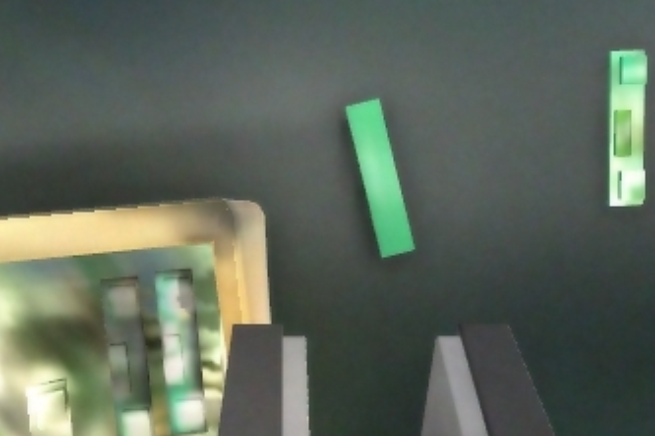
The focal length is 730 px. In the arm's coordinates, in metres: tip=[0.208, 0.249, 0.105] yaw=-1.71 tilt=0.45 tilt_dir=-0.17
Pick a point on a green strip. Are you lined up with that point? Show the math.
Green strip: pixel (630, 63)
Where the gripper would land: (322, 254)
Error right in the image ~ 0.077 m
Error up in the image ~ 0.050 m
Image right, in the arm's axes = (cos(yaw), sin(yaw)) = (cos(-1.71), sin(-1.71)) = (-0.139, -0.990)
Image up, in the arm's axes = (-sin(yaw), cos(yaw)) = (0.990, -0.139)
Move = error right * image right + error up * image up = 0.077 * (-0.139, -0.990) + 0.050 * (0.990, -0.139) = (0.039, -0.083) m
Target = tip + move = (0.208, 0.249) + (0.039, -0.083) = (0.247, 0.166) m
Distance to move = sqrt(0.039**2 + (-0.083)**2) = 0.092 m
Lined up (within 0.02 m)? 0.092 >= 0.02, so no
